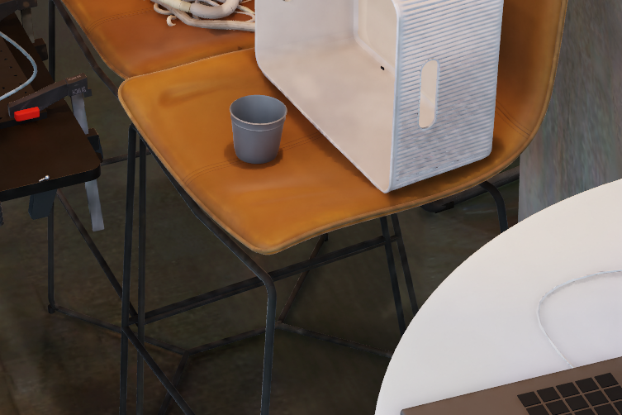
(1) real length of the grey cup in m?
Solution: 0.10 m
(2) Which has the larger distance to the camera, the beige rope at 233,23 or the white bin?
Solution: the beige rope
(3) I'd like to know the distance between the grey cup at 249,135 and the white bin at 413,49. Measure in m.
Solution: 0.30 m
